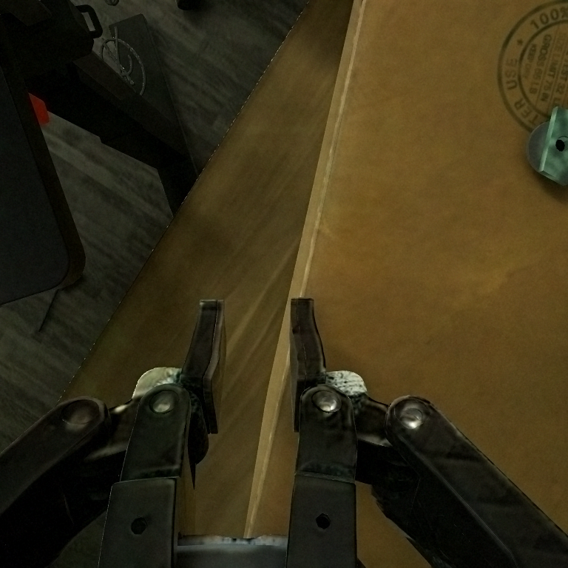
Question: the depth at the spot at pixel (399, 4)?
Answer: Roughly 16.0 centimeters

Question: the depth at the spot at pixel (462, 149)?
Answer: Roughly 16.4 centimeters

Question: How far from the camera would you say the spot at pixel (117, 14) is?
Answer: Roughly 109.1 centimeters

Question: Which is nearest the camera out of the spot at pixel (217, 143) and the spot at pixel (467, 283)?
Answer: The spot at pixel (467, 283)

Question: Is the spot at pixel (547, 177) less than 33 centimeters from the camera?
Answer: Yes

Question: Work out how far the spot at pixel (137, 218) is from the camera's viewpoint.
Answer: Roughly 113.9 centimeters

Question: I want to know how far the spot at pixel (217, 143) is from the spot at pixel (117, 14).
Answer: Roughly 38.6 centimeters

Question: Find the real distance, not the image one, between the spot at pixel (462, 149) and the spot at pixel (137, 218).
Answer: Roughly 107.3 centimeters

